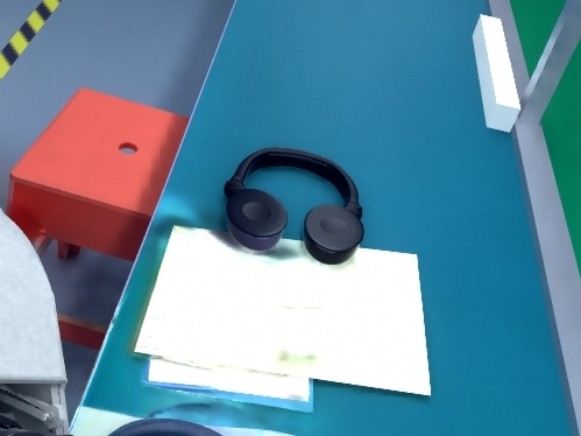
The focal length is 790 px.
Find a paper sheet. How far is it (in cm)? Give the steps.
Pixel: (211, 273)
Edges: (154, 286), (423, 325)
Span in pixels = sqrt((423 - 154)**2 + (325 - 286)**2) = 272 px
Actual span ~ 28.2 cm
Distance from the camera = focal length * actual span / span in pixels = 790 * 28.2 / 272 = 81.9 cm
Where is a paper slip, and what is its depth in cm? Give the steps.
Pixel: (302, 395)
Edges: (146, 369), (313, 395)
Span in pixels = sqrt((313 - 146)**2 + (395 - 369)**2) = 169 px
Actual span ~ 15.5 cm
Distance from the camera = focal length * actual span / span in pixels = 790 * 15.5 / 169 = 72.5 cm
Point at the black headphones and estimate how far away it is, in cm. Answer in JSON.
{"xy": [335, 234], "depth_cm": 87.5}
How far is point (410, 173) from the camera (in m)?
1.042
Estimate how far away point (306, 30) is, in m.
1.287
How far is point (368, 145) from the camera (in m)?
1.072
